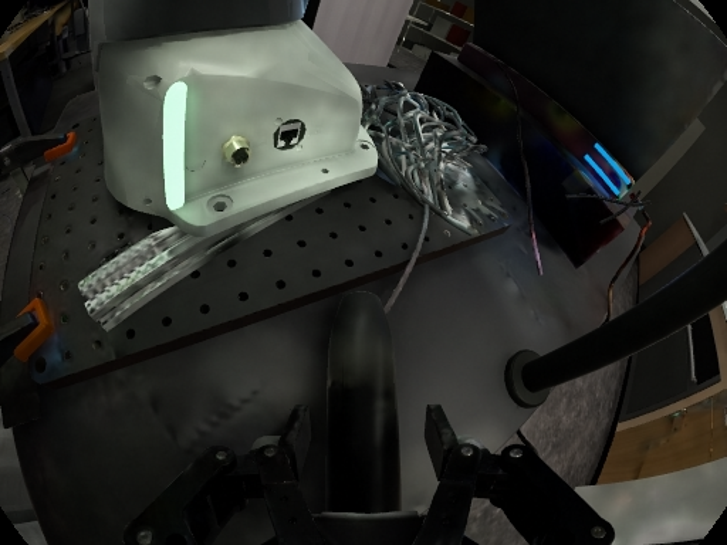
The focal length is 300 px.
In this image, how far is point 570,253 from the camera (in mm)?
331

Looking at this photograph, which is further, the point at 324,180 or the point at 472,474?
the point at 324,180

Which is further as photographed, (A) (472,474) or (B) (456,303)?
(B) (456,303)

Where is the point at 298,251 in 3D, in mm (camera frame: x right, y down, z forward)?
(-44, -14, 200)

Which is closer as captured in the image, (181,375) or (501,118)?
(181,375)

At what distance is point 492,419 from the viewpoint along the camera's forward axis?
19.0cm

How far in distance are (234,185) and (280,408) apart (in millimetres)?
139

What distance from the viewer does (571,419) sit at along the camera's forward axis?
1129 millimetres

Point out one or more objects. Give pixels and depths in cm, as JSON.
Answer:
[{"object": "black cylinder", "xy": [355, 413], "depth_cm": 13.4}]

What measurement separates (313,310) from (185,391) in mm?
100

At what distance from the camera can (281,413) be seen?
156 millimetres

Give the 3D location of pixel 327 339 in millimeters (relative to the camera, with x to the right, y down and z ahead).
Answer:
(-24, 44, 190)

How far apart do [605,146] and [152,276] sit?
50.4 centimetres

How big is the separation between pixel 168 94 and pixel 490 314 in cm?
27.2

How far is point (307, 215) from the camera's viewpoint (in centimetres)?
22.0

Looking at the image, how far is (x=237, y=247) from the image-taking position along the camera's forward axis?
0.615ft

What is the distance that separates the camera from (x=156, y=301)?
15.0cm

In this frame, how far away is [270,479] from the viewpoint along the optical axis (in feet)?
0.26
